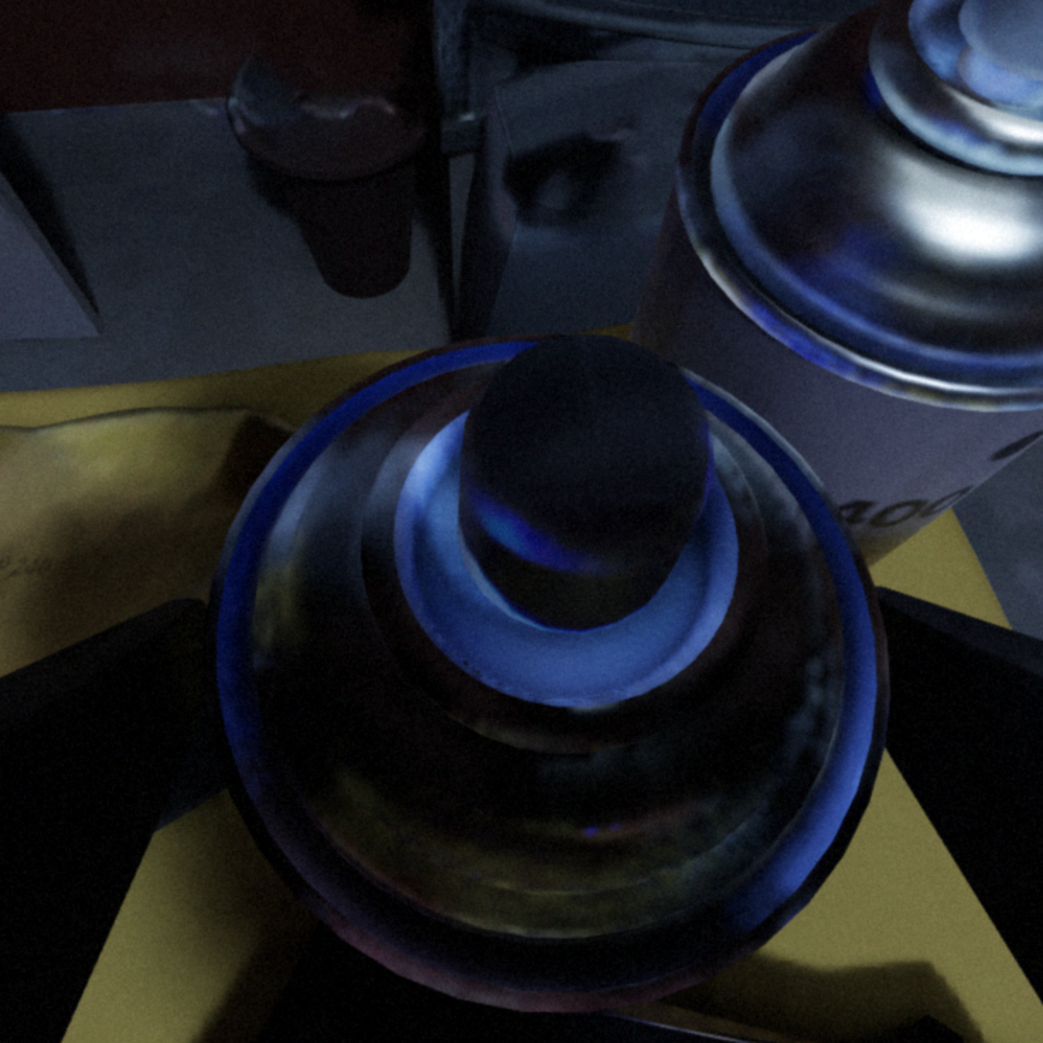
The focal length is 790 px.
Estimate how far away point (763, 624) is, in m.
0.066
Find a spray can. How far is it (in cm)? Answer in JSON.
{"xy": [595, 593], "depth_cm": 5.0}
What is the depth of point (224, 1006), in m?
0.197
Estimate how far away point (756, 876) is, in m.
0.072
